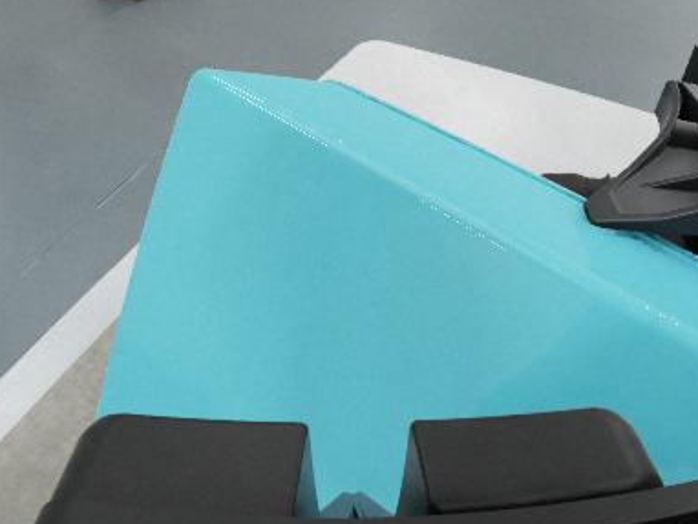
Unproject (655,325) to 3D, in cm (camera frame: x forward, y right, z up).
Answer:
(14.8, 7.9, -1.9)

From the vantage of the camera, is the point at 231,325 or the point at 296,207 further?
the point at 231,325

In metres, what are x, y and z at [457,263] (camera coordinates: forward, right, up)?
(0.179, 0.031, -0.001)

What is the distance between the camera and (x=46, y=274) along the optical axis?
1.439 m

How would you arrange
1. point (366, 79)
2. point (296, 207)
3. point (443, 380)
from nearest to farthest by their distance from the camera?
point (443, 380) < point (296, 207) < point (366, 79)

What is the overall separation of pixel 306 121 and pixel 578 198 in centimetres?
11.7

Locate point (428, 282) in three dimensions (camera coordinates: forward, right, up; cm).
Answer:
(18.5, 2.4, -0.6)

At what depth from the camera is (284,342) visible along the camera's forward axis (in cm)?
22.0

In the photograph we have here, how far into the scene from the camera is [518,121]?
2.112ft

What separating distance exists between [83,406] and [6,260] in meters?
1.286

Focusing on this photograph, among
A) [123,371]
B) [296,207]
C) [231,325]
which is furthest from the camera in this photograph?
[123,371]

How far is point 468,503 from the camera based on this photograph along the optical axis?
44 millimetres

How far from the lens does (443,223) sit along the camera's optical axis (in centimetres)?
18.0

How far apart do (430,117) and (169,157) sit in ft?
1.461

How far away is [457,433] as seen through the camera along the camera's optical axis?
0.164ft

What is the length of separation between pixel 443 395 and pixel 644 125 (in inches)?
22.96

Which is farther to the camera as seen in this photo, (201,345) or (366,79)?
(366,79)

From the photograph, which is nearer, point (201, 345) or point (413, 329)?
point (413, 329)

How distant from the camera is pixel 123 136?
1.846m

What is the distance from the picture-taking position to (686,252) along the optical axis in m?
0.220

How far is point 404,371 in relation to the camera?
193 millimetres

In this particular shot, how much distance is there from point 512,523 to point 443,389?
148 millimetres

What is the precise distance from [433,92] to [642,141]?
24.4 cm
